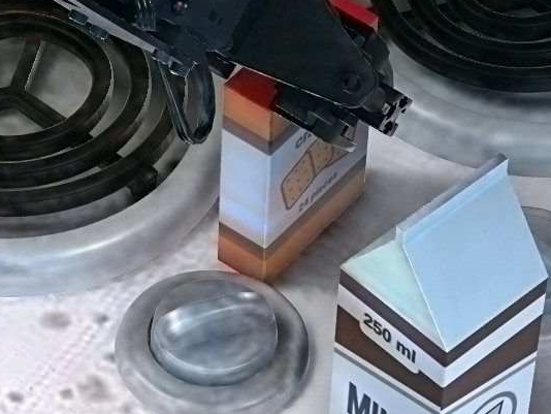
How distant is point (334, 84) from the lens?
0.817 meters

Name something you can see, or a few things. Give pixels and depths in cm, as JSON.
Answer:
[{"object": "stove knob", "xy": [228, 325], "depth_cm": 90.5}]

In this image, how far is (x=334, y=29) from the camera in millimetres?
820

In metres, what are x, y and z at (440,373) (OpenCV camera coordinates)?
(0.042, 0.042, 0.832)

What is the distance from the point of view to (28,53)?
979mm

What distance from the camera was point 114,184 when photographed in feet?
3.072

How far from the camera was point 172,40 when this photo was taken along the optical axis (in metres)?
0.756

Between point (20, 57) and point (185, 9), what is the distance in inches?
9.19

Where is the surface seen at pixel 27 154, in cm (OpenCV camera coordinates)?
(-7.2, -1.5, 94.5)

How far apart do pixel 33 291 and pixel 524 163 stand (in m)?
0.151

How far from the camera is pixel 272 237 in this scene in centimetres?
92.2

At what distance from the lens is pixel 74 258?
925 millimetres

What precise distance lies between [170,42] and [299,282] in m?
0.192

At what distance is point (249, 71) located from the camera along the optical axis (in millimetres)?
891
